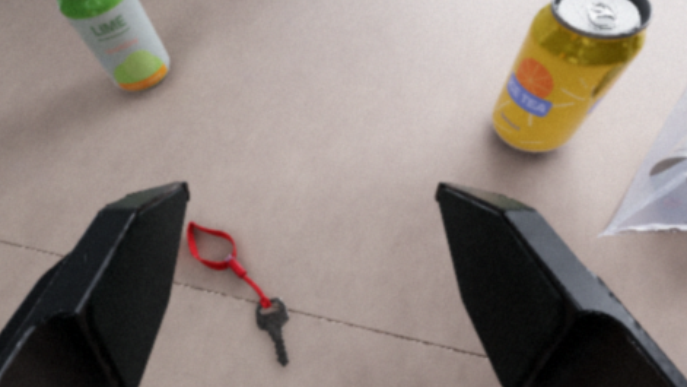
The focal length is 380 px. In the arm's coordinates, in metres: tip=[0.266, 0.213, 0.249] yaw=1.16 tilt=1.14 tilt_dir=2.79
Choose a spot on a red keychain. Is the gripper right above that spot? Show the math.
Red keychain: pixel (269, 320)
Spot straight below the gripper: (340, 323)
Offset right in the picture ≈ -0.053 m
Offset up in the picture ≈ 0.003 m
Picture right, in the arm's axes = (cos(yaw), sin(yaw)) = (cos(1.16), sin(1.16)) = (0.399, 0.917)
Picture up, in the arm's axes = (-sin(yaw), cos(yaw)) = (-0.917, 0.399)
Move = offset right * picture right + offset up * picture up = -0.053 * (0.399, 0.917) + 0.003 * (-0.917, 0.399) = (-0.024, -0.047) m
Target = tip + move = (0.266, 0.213) + (-0.024, -0.047) = (0.242, 0.166) m
Length of the move = sqrt((-0.024)^2 + (-0.047)^2) = 0.053 m
Lined up (within 0.02 m)? 0.053 >= 0.02, so no
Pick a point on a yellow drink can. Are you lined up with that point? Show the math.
Yellow drink can: pixel (541, 98)
Spot straight below the gripper: (340, 323)
Offset right in the picture ≈ 0.151 m
Offset up in the picture ≈ 0.134 m
Picture right, in the arm's axes = (cos(yaw), sin(yaw)) = (cos(1.16), sin(1.16)) = (0.399, 0.917)
Picture up, in the arm's axes = (-sin(yaw), cos(yaw)) = (-0.917, 0.399)
Move = offset right * picture right + offset up * picture up = 0.151 * (0.399, 0.917) + 0.134 * (-0.917, 0.399) = (-0.063, 0.192) m
Target = tip + move = (0.266, 0.213) + (-0.063, 0.192) = (0.203, 0.405) m
Length of the move = sqrt((-0.063)^2 + 0.192^2) = 0.202 m
Lined up (within 0.02 m)? 0.202 >= 0.02, so no
